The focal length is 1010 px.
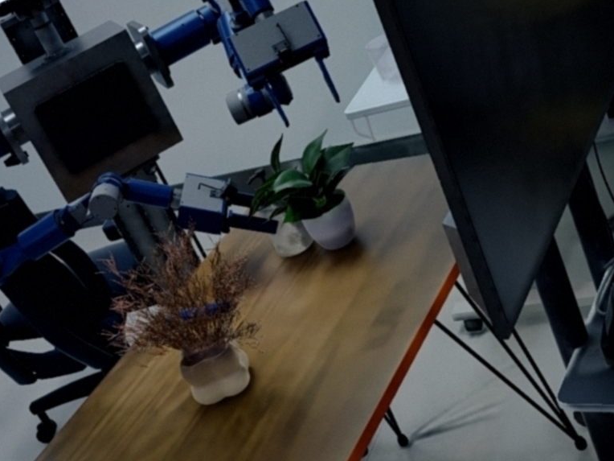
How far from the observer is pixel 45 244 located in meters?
1.87

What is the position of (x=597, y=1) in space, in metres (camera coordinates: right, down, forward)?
(0.379, -0.299, 1.325)

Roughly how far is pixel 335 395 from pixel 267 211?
1.627 feet

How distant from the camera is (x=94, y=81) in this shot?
6.800ft

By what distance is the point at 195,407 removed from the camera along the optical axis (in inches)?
63.68

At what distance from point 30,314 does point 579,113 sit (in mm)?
1817

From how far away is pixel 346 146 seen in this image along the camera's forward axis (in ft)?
6.04

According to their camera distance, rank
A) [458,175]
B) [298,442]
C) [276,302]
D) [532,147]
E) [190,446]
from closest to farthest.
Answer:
[458,175] → [532,147] → [298,442] → [190,446] → [276,302]

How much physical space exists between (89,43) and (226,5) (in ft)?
0.96

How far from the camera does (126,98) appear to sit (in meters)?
2.11

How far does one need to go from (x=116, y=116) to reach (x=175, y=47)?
0.20 m

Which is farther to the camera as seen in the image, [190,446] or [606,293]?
[606,293]

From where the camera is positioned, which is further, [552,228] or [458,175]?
[552,228]

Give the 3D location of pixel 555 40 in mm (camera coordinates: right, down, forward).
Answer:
(289, -220, 1180)

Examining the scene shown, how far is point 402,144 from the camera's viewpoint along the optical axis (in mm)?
3840

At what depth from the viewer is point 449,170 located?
0.92m

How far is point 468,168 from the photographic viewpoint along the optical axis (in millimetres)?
954

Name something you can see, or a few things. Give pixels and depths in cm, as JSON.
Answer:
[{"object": "potted green plant", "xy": [315, 212], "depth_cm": 182.1}]
